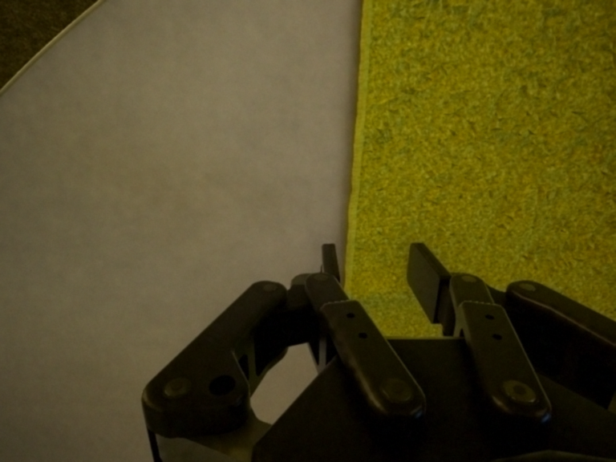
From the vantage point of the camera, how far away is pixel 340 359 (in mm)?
89

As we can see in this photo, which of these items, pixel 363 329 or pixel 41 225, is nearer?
pixel 363 329

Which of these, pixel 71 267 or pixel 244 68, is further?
pixel 71 267

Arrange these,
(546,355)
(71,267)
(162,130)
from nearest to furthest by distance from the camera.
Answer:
(546,355) < (162,130) < (71,267)

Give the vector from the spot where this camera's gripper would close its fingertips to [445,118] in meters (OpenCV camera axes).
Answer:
(0.039, -0.072, 0.005)

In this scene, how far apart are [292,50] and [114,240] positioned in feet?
0.48

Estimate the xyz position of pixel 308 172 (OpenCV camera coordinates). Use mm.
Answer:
(0, -33, 189)

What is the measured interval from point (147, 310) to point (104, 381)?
0.07 metres

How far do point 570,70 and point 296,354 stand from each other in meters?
0.22

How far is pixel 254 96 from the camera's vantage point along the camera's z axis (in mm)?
176

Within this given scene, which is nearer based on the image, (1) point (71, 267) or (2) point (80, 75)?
(2) point (80, 75)

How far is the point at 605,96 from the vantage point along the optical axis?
171mm

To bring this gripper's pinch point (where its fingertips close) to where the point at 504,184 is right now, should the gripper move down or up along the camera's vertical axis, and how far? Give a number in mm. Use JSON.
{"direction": "up", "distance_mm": 40}

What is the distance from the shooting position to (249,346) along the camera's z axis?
0.331 feet

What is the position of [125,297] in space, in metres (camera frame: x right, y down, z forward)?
(-0.116, 0.043, 0.218)

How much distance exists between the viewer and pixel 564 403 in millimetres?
76

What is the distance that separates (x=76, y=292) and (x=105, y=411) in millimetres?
101

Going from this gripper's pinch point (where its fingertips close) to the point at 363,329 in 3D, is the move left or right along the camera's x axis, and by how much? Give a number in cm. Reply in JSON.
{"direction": "left", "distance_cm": 1.7}

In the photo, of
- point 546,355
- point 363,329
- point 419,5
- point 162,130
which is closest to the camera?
point 363,329

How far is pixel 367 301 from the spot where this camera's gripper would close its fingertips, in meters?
0.05

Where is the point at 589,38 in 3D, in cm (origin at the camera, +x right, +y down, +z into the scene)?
(13.4, -9.2, 16.3)

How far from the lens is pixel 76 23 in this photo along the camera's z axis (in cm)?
16.5

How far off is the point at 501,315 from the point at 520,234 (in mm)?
123

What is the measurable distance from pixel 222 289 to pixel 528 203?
18.6cm

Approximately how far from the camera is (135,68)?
0.562 feet

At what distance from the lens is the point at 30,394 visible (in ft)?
0.81

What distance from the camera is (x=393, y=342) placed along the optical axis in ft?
0.31
